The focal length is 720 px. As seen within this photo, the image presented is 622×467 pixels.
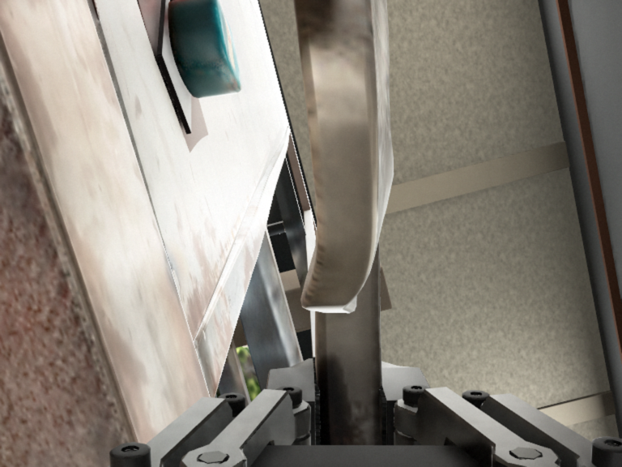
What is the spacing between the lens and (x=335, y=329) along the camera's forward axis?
17.9cm

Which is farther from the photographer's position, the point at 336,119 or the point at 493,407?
the point at 493,407

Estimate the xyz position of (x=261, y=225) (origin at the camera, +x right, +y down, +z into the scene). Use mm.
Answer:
(-53, -8, 767)

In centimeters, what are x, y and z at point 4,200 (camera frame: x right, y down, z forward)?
(-8.4, -0.9, 19.7)

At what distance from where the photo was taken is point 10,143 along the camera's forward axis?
194mm

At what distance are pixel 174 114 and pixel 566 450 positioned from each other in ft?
1.082

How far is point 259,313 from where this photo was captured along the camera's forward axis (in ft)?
4.030

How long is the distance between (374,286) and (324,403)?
0.103 ft

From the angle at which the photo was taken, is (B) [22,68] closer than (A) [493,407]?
No

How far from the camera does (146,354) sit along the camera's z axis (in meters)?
0.242

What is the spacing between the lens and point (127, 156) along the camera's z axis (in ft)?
0.930

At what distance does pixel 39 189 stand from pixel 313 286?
0.107 meters

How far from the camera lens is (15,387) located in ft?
0.682

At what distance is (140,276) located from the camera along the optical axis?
0.260m

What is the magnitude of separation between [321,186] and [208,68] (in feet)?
1.131

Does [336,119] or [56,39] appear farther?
[56,39]

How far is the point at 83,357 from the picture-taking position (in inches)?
8.09
